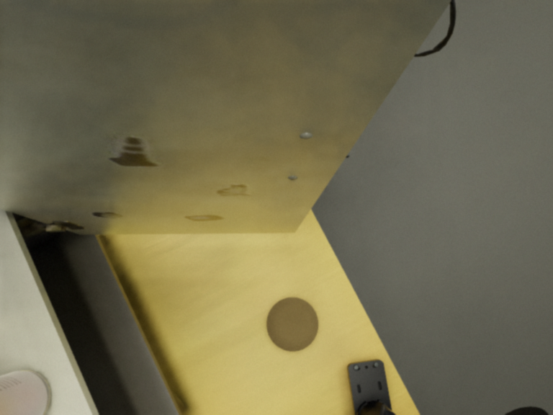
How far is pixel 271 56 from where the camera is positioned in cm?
16.6

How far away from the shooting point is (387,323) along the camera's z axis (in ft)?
4.973

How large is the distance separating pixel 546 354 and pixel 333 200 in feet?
3.327

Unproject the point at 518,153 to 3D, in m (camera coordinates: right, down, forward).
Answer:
(1.047, -0.233, 1.696)

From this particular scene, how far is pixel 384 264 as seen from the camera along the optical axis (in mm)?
1563

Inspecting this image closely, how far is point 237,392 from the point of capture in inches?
29.20

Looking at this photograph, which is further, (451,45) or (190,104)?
(451,45)

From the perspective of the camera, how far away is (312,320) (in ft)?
2.534

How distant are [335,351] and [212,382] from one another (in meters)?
0.242

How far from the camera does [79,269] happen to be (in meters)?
0.643

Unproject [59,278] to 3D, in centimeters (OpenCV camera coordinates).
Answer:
(-35.4, 11.6, 63.9)

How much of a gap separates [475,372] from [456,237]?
1.700 ft

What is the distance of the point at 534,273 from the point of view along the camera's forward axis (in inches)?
62.52

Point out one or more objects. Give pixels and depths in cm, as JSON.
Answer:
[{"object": "coaster", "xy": [294, 323], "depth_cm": 77.0}]

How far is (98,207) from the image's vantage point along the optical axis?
45.1 cm

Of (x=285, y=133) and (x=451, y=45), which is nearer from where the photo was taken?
(x=285, y=133)

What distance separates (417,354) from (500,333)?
0.344 metres

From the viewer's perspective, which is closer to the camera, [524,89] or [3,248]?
[3,248]
